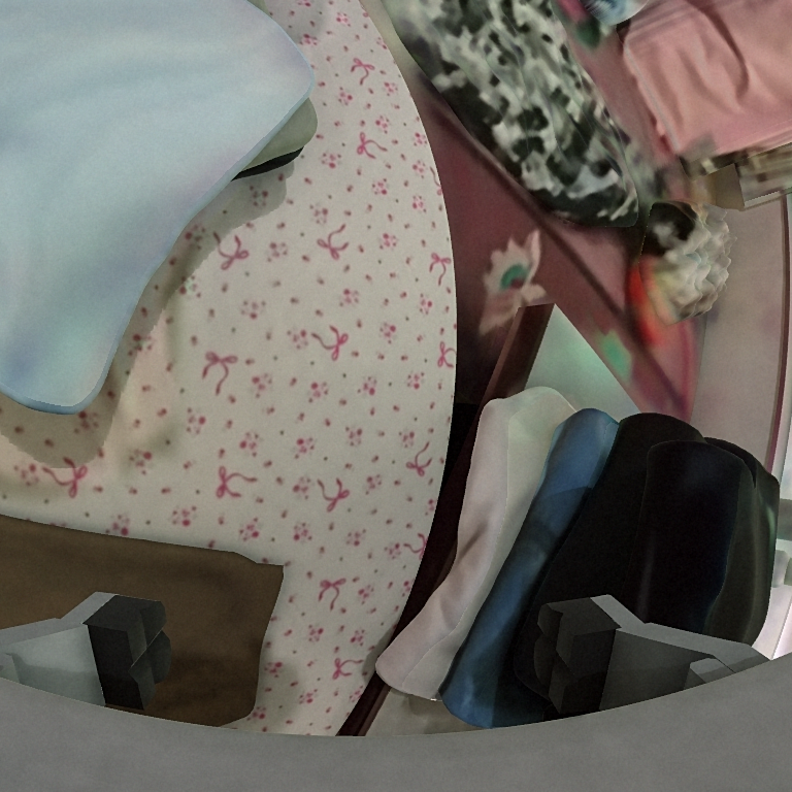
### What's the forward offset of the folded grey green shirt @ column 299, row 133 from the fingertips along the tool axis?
188 millimetres

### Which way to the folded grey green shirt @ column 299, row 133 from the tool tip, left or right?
left

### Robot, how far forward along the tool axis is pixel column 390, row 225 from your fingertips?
311 millimetres

